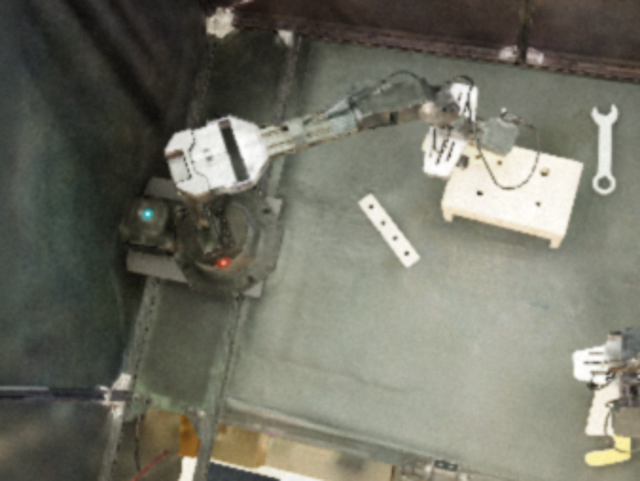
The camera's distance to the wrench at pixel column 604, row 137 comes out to 149 centimeters.
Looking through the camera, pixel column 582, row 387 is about 144 centimeters away.
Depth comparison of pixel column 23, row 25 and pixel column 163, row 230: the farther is pixel column 163, row 230.
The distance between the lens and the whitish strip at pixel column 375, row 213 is 155 centimeters.
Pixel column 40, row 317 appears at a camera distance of 125 centimeters.
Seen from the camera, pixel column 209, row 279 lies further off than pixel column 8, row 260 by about 40 centimeters.
